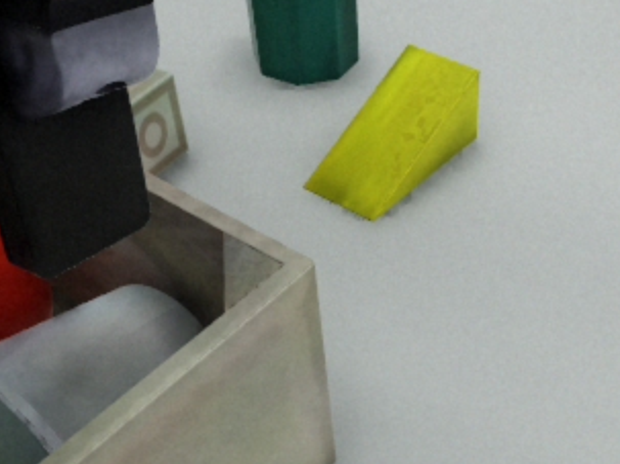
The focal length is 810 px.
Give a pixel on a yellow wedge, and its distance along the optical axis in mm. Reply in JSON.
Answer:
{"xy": [383, 154], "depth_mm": 259}

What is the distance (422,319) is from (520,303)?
2.8 centimetres

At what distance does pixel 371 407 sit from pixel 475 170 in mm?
102

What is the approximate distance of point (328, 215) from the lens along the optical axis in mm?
255

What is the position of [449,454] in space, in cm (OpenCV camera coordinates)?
(3.3, 5.2, 18.5)

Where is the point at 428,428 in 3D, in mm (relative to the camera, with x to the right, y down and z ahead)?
(29, 47, 192)

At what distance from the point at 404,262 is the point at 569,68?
0.129m

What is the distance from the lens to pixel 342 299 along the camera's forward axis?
227 mm

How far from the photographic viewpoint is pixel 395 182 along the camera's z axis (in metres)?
0.252

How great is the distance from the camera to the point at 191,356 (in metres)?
0.131

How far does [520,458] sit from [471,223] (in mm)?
85

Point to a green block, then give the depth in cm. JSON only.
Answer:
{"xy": [305, 3], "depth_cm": 29.2}

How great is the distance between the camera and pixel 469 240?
0.242 meters

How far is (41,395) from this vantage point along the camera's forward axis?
0.488 feet

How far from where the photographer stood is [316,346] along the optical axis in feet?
0.518

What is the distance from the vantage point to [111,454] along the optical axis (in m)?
0.123
